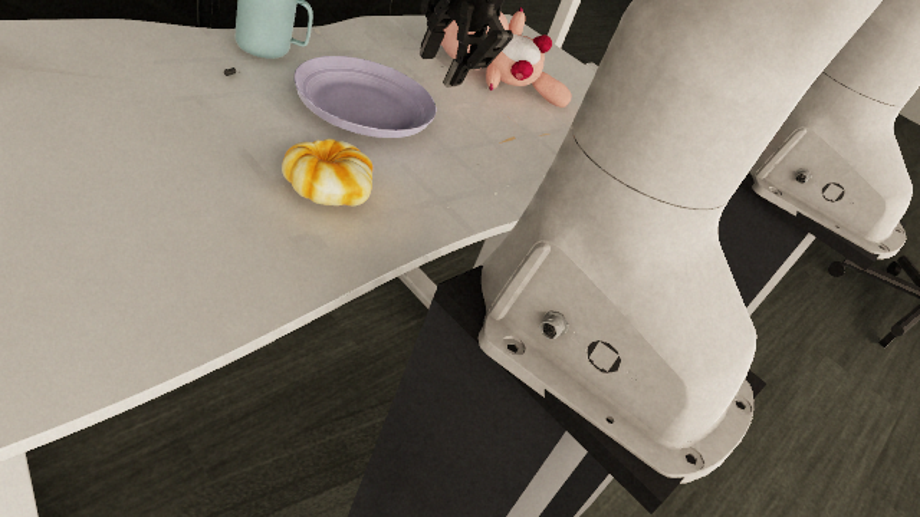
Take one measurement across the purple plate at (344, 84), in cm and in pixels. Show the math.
Real size ≈ 19.2 cm
Edge pixels: (294, 74), (432, 119)
Apparent size = √((432 − 294)² + (119 − 74)²) = 145 px
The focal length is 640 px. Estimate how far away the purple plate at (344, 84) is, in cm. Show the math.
Distance = focal length × real size ÷ apparent size = 640 × 19.2 ÷ 145 = 84.7 cm
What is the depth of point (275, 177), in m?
0.714
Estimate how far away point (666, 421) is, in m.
0.404
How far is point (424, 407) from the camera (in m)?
0.545
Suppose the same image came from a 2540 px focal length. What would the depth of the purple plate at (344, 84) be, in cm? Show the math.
Distance = focal length × real size ÷ apparent size = 2540 × 19.2 ÷ 145 = 336.3 cm
